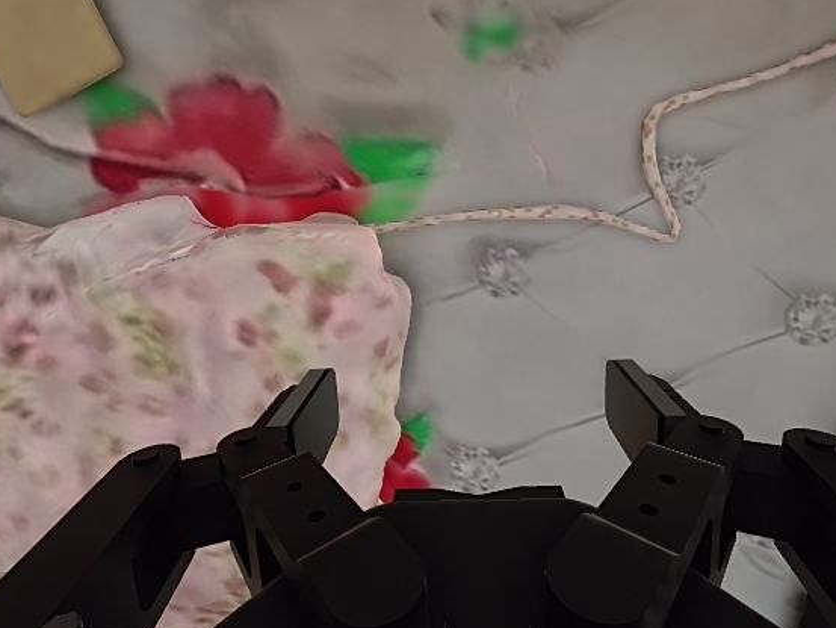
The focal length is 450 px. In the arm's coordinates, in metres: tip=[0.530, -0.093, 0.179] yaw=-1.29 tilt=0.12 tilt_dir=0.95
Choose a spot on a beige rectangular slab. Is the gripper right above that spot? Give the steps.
Beige rectangular slab: pixel (18, 26)
Where the gripper would land: (479, 310)
Error right in the picture ≈ -0.270 m
Error up in the picture ≈ 0.182 m
Picture right, in the arm's axes = (cos(yaw), sin(yaw)) = (cos(-1.29), sin(-1.29)) = (0.277, -0.961)
Picture up, in the arm's axes = (-sin(yaw), cos(yaw)) = (0.961, 0.277)
Move = error right × picture right + error up × picture up = -0.270 × (0.277, -0.961) + 0.182 × (0.961, 0.277) = (0.100, 0.310) m
New position = tip + move = (0.530, -0.093) + (0.100, 0.310) = (0.630, 0.217) m
Distance to move = √(0.100² + 0.310²) = 0.326 m
Lined up (within 0.02 m)? 0.326 ≥ 0.02, so no
